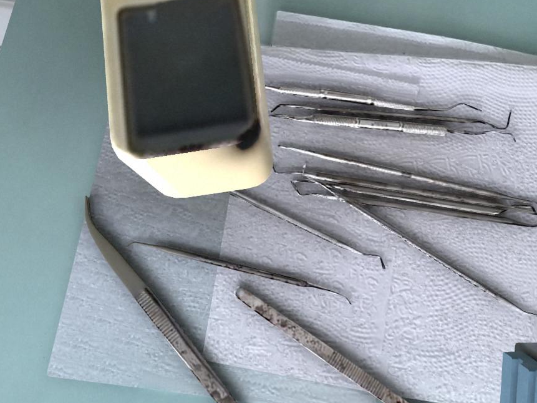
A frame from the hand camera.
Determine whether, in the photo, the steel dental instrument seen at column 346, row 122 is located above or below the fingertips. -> The steel dental instrument seen at column 346, row 122 appears above the fingertips in the photo.
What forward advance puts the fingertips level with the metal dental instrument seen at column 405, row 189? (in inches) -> Something like 7.7 in.
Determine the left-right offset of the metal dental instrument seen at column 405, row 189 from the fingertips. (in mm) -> Estimate: 100 mm to the right.
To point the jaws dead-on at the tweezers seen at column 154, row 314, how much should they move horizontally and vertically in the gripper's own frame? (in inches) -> The in-plane displacement from the gripper axis to the tweezers seen at column 154, row 314 amounts to 2.1 in to the left and 1.7 in down.
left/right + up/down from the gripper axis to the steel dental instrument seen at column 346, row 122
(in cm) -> The alignment correction needed for the steel dental instrument seen at column 346, row 122 in the gripper's own frame is 6.5 cm to the right and 6.8 cm up.
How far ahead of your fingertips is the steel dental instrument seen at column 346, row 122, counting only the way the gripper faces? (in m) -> Something like 0.207 m.
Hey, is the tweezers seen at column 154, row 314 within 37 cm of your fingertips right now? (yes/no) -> yes
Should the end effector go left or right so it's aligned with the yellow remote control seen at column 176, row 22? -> Left for the yellow remote control seen at column 176, row 22.
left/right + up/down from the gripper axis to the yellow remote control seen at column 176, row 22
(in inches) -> Go 0.8 in to the left and 3.3 in up.
